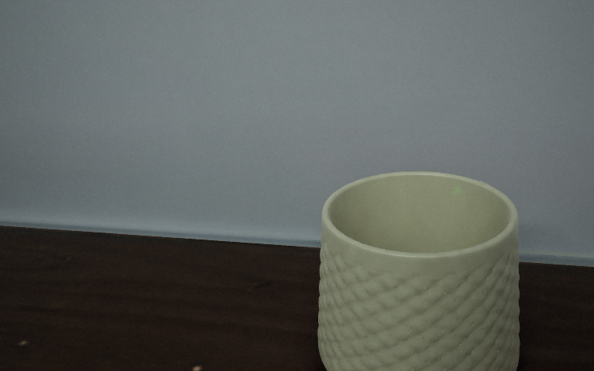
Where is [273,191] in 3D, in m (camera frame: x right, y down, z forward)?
(-0.018, 0.005, 0.466)

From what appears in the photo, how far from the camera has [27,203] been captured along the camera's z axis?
0.537 m

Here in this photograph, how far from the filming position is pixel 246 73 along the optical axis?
1.415ft

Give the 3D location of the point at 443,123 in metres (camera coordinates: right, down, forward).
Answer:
(0.101, -0.043, 0.409)

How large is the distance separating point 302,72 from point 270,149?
0.065 metres

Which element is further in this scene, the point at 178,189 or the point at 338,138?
the point at 178,189

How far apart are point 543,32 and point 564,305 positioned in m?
0.167

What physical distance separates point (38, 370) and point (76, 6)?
0.265 meters

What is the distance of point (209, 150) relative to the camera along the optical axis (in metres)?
0.466

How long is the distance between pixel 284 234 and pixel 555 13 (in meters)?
0.250

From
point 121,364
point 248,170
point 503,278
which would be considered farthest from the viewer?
point 248,170

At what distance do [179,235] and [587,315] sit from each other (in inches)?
12.27

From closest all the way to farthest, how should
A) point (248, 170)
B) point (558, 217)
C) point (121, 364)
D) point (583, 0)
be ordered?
point (121, 364)
point (583, 0)
point (558, 217)
point (248, 170)

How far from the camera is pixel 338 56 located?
0.409 meters

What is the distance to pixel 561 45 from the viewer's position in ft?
1.212

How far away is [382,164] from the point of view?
433 mm

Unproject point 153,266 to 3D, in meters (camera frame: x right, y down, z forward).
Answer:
(-0.101, 0.057, 0.418)

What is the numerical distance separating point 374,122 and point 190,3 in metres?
0.155

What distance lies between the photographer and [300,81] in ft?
1.389

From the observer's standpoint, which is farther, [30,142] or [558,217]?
[30,142]

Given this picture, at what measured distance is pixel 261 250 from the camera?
1.405 ft

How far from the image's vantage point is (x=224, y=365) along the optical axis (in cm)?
31.7

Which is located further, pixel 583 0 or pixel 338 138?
pixel 338 138
